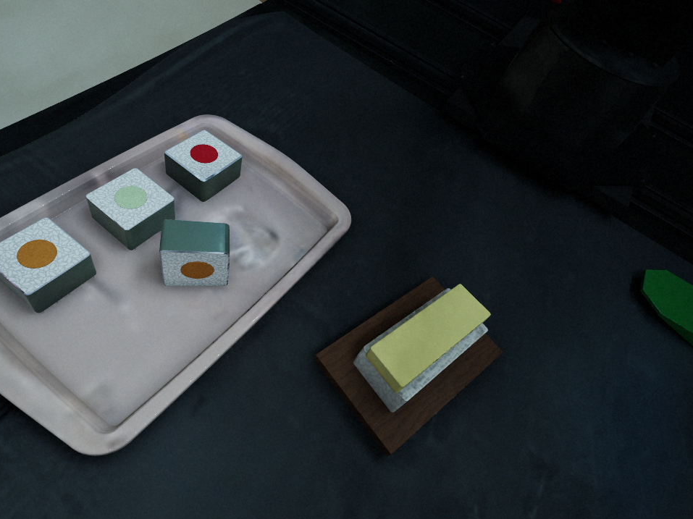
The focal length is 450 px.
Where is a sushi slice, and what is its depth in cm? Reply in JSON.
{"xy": [35, 277], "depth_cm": 23.2}
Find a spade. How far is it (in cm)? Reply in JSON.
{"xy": [686, 310], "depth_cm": 35.0}
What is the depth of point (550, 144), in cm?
41.0
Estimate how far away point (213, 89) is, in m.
0.38
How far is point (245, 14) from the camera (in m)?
0.46
